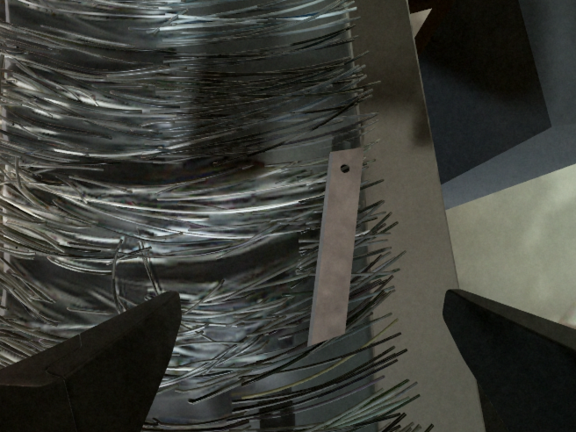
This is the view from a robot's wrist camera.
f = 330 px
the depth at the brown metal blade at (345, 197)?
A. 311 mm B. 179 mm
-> B
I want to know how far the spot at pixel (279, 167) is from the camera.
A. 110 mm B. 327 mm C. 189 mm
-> C
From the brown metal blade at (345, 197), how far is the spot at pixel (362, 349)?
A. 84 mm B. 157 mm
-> A
